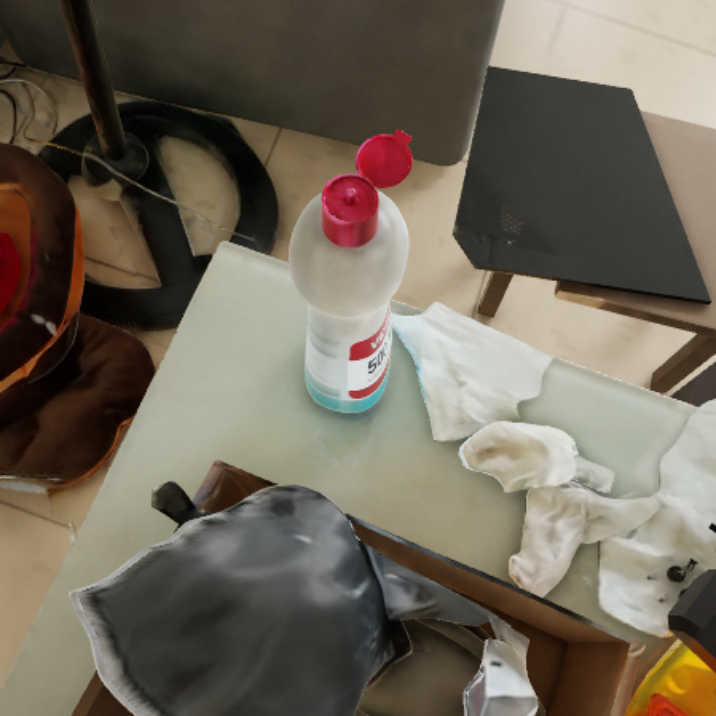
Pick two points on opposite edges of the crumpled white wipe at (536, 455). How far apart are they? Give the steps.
True span: about 4.4 cm
Endpoints: (536, 425), (536, 489)
Span in the image = 489 - 425 = 64 px
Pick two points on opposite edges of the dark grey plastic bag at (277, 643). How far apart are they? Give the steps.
True span: about 12.9 cm
Endpoints: (154, 545), (357, 707)
Span in the image = sqrt((357 - 154)^2 + (707 - 545)^2) = 260 px
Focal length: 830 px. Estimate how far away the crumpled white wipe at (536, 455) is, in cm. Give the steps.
Distance from the camera = focal length * true span / span in the image = 830 * 4.4 / 64 = 57.1 cm
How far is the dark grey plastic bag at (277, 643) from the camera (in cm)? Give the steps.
Distance from the camera = focal length * true span / span in the image = 830 * 12.9 / 260 = 41.2 cm
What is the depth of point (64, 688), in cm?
51.4
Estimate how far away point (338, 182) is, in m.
0.373
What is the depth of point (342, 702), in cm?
41.0
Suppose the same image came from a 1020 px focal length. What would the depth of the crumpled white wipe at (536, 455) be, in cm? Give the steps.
Distance from the camera = focal length * true span / span in the image = 1020 * 4.4 / 64 = 70.1 cm
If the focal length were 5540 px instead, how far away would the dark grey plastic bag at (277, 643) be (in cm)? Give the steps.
Distance from the camera = focal length * true span / span in the image = 5540 * 12.9 / 260 = 274.9 cm
